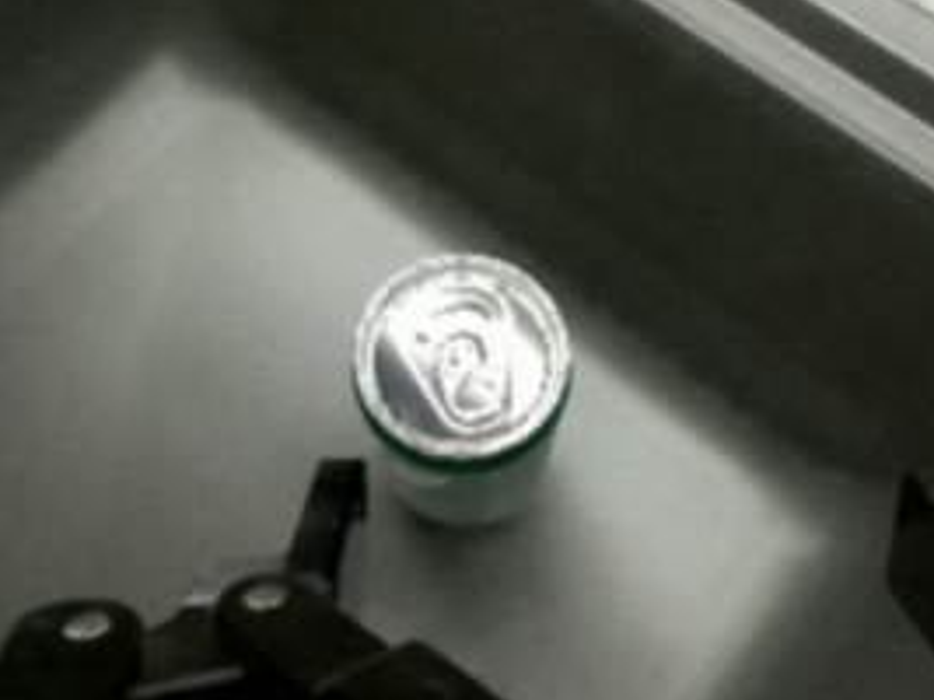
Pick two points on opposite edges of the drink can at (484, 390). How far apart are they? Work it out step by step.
Real size ~ 5.3 cm
Endpoints: (353, 390), (569, 390)
Size in pixels = 569 - 353 = 216 px
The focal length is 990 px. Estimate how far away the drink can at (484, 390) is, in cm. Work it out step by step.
Depth = focal length * real size / size in pixels = 990 * 5.3 / 216 = 24.3 cm
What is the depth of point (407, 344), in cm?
25.0
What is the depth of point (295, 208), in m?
0.373
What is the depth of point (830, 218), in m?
0.271
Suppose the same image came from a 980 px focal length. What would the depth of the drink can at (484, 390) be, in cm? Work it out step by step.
Depth = focal length * real size / size in pixels = 980 * 5.3 / 216 = 24.0 cm
